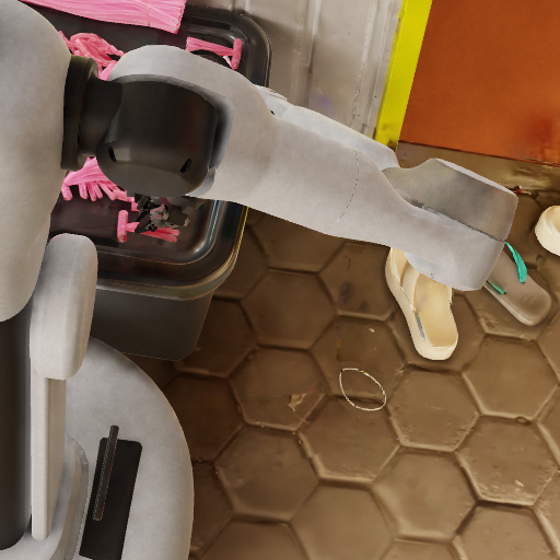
Query: What's the depth to point column 546, row 555 in feet?
Result: 6.8 ft
Query: What's the depth to point column 60, row 133 in feet?
Result: 3.6 ft
Query: What's the depth to point column 257, row 203 in feet?
Result: 3.9 ft
